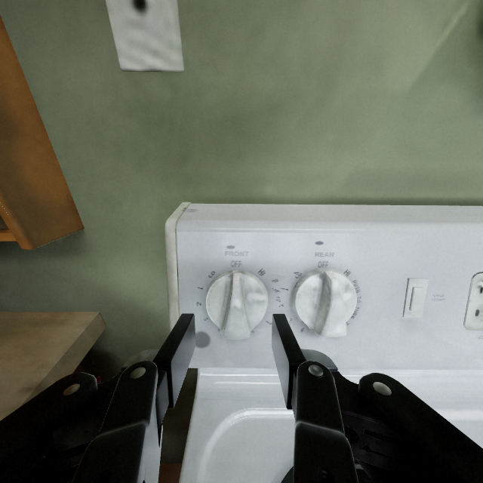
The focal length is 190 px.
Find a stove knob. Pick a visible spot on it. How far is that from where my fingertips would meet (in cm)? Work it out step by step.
Where the fingertips would meet: at (233, 327), depth ≈ 11.2 cm
Stove knob: at (226, 303), depth ≈ 15.1 cm
Forward = object depth − fingertip depth = 15.1 − 11.2 = 3.9 cm
Right of the fingertips ≈ -0.8 cm
Down from the fingertips ≈ -0.1 cm
Distance = √(forward² + right² + down²) = √(3.9² + (-0.8)² + (-0.1)²) = 4.0 cm
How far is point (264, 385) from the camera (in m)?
0.256
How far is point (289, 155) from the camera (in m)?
0.247
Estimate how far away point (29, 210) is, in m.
0.215
